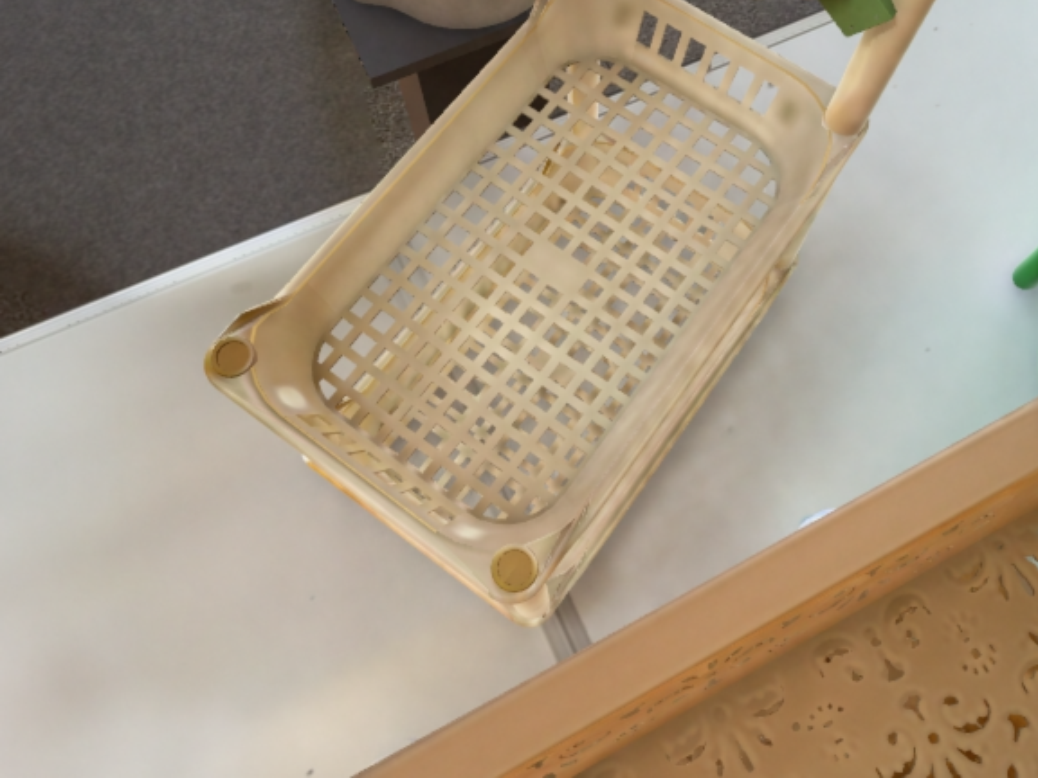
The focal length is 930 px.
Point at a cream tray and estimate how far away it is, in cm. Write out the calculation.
Location: (283, 391)
Endpoints: (355, 494), (717, 19)
Span in pixels = sqrt((717 - 355)**2 + (494 - 19)**2) = 597 px
Real span ~ 28.7 cm
Depth = focal length * real span / span in pixels = 930 * 28.7 / 597 = 44.7 cm
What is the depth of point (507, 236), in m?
0.460
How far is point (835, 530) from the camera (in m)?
0.236
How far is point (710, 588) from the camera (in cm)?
23.1
